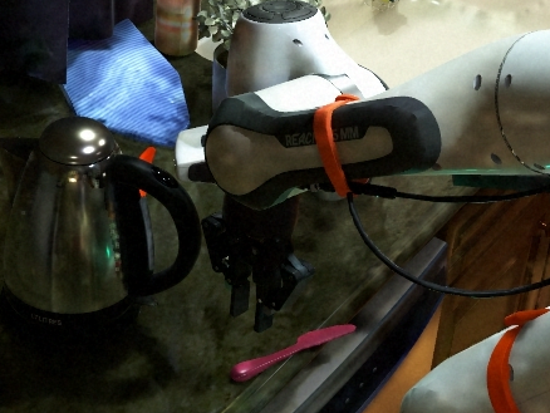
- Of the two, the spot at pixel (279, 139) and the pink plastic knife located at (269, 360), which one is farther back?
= pink plastic knife located at (269, 360)
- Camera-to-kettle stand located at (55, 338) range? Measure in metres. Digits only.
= 1.70
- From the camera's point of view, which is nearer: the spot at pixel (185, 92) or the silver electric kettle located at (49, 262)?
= silver electric kettle located at (49, 262)
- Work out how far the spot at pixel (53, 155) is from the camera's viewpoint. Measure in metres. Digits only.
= 1.60
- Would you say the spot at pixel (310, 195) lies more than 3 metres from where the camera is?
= no
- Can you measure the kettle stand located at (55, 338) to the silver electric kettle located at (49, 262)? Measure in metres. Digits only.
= 0.10
